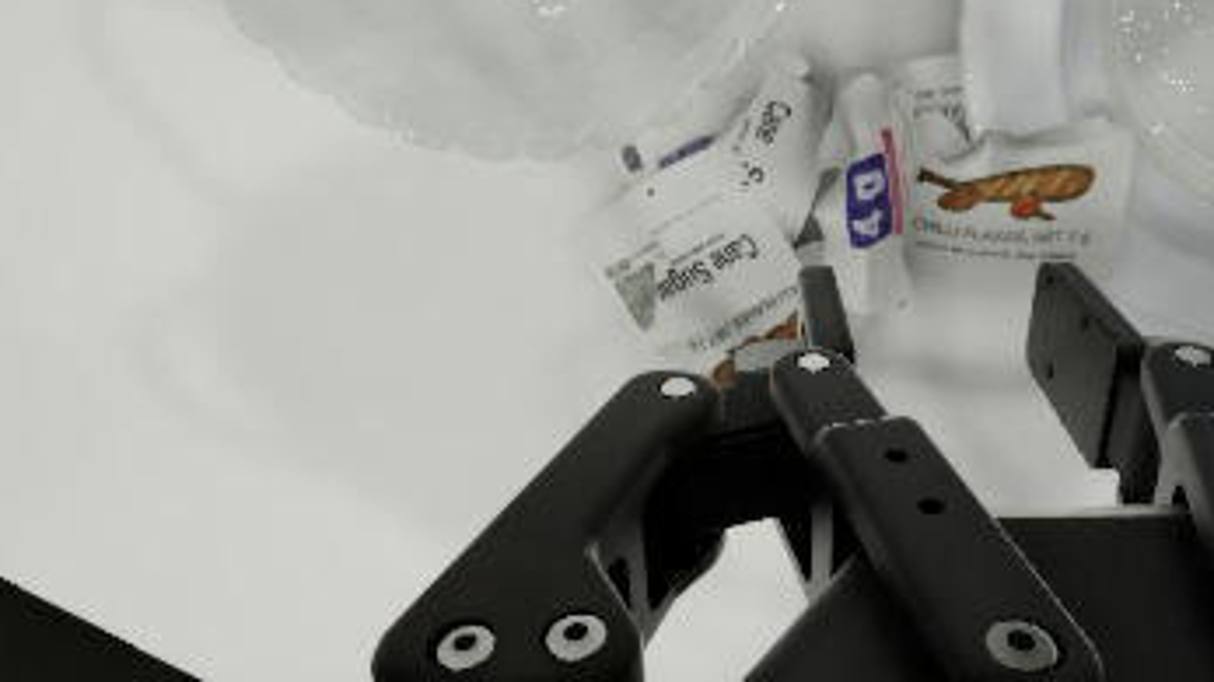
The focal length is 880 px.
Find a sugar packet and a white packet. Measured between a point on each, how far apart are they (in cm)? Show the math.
Sugar packet: at (781, 169), depth ≈ 21.4 cm
White packet: at (855, 253), depth ≈ 20.8 cm
Difference in the image plane ≈ 2.7 cm
Depth difference = 21.4 - 20.8 = 0.6 cm
Distance = sqrt(difference in the image plane^2 + depth difference^2) = sqrt(2.7^2 + 0.6^2) = 2.8 cm
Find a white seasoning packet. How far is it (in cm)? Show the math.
Pixel: (1012, 229)
Edge pixels: (910, 193), (1125, 202)
Size in the image = sqrt((1125 - 910)^2 + (202 - 193)^2) = 215 px
Real size ≈ 5.3 cm
Depth = focal length * real size / size in the image = 880 * 5.3 / 215 = 21.7 cm
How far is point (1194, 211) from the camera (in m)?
0.23
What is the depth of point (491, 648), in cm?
7.7
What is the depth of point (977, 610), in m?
0.07
